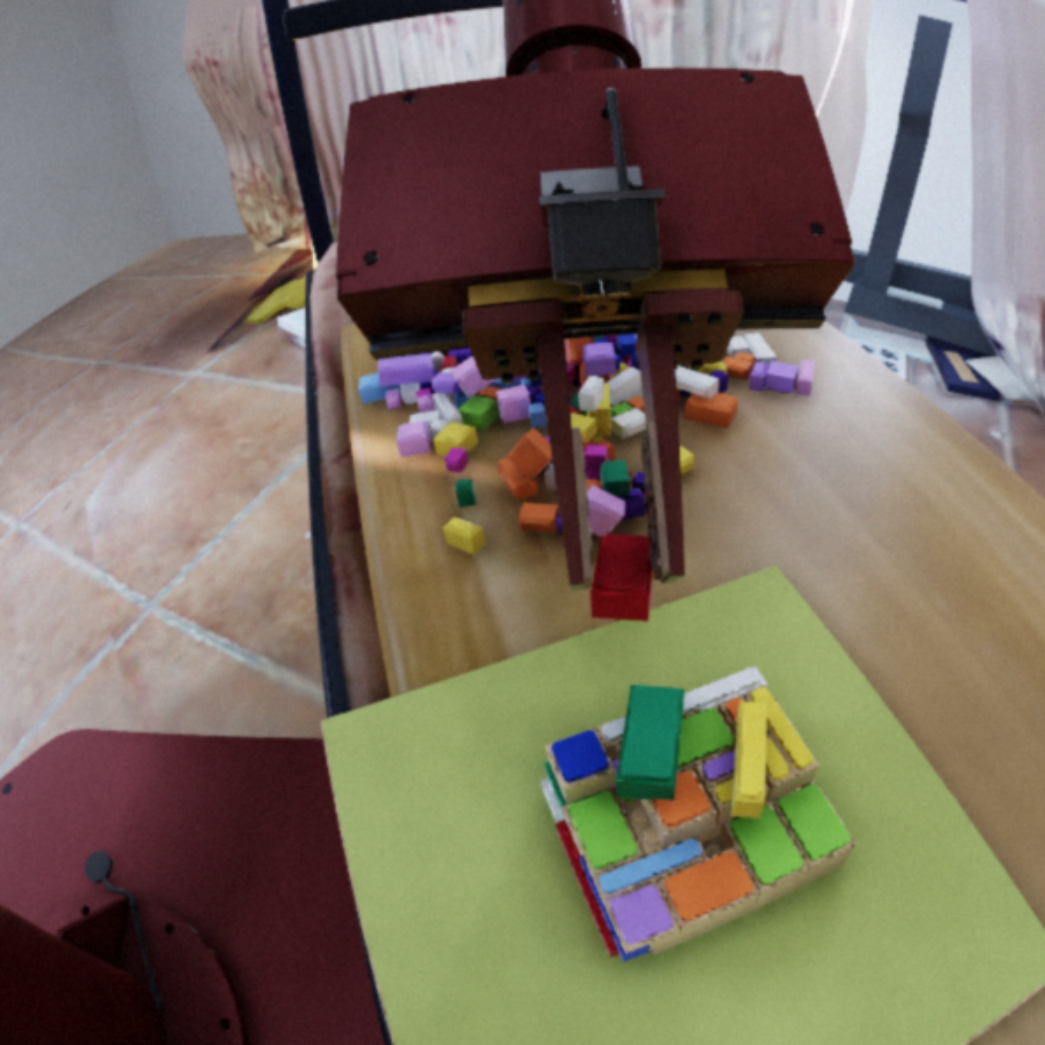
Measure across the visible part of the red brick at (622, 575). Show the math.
Actual span ~ 2.5 cm
Endpoints: (619, 619), (625, 535)
Span in the image = sqrt((625 - 619)**2 + (619 - 535)**2) = 84 px
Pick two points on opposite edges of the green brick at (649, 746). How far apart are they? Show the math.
Actual span ~ 3.2 cm
Endpoints: (644, 798), (655, 686)
Span in the image = sqrt((655 - 644)**2 + (798 - 686)**2) = 113 px
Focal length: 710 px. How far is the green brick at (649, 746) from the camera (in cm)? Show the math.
Distance from the camera = focal length * actual span / span in the image = 710 * 3.2 / 113 = 20.1 cm
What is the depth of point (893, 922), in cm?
17.7
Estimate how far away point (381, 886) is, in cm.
19.9
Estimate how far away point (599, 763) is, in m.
0.20
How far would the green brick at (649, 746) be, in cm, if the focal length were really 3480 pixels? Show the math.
Distance from the camera = focal length * actual span / span in the image = 3480 * 3.2 / 113 = 98.5 cm
